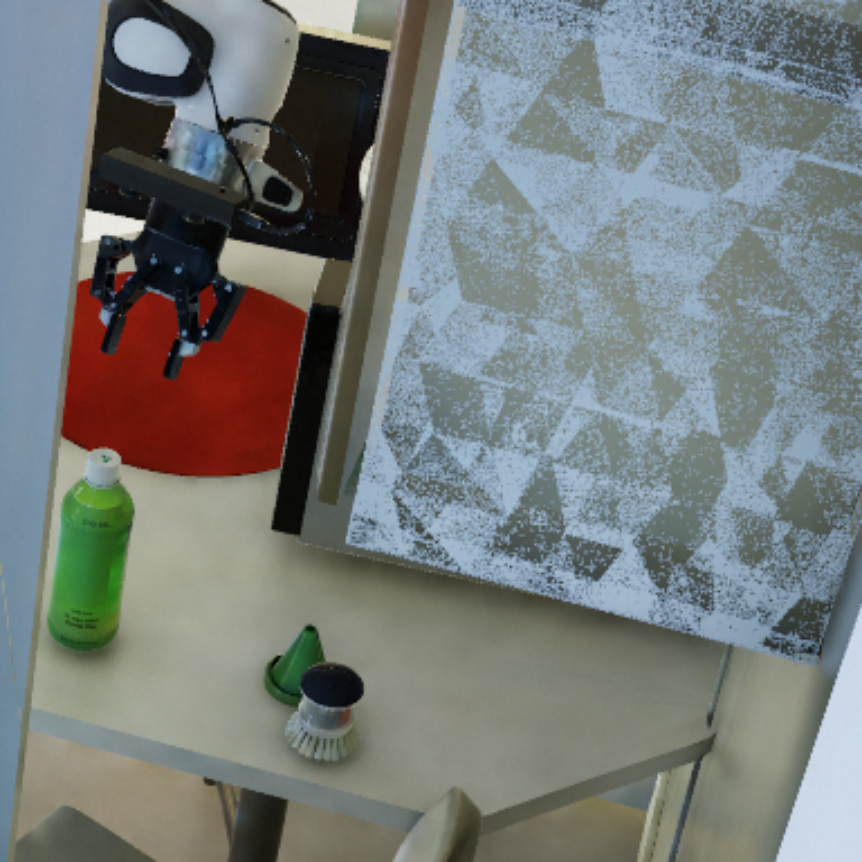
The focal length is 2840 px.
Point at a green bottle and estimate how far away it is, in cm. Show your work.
Position in the image: (93, 611)
Endpoints: (56, 558), (125, 567)
Span in pixels = √((125 − 56)² + (567 − 558)²) = 70 px
Real span ≈ 6.3 cm
Distance from the camera = focal length × real span / span in pixels = 2840 × 6.3 / 70 = 255.6 cm
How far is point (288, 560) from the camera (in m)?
2.82
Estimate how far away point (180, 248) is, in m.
2.58
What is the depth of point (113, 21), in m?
2.53
